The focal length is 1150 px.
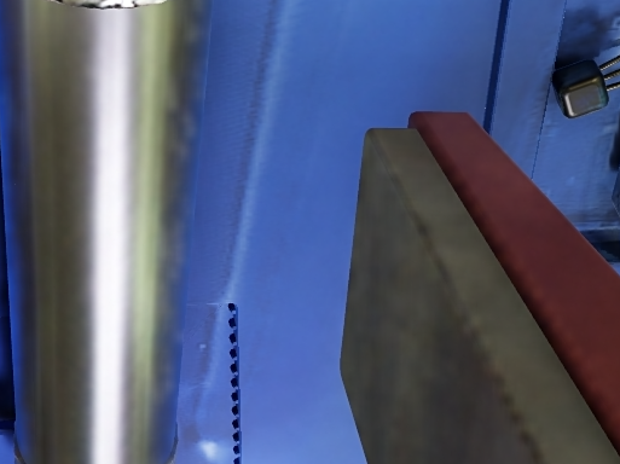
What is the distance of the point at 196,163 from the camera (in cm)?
10.3

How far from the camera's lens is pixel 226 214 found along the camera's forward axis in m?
0.128

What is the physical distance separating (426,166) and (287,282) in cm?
7.1

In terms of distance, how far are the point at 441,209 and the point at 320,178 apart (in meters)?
0.065

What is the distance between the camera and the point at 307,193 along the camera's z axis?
0.127 metres

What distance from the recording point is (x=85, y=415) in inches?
4.58

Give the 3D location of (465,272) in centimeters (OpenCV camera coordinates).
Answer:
(0.7, 0.2, 5.5)

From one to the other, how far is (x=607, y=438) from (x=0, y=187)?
90 mm

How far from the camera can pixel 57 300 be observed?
0.106m

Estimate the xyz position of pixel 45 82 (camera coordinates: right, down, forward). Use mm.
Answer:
(-21, -12, 89)

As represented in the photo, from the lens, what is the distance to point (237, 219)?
0.128 meters

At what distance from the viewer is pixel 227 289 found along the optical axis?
136mm

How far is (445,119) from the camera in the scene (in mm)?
72
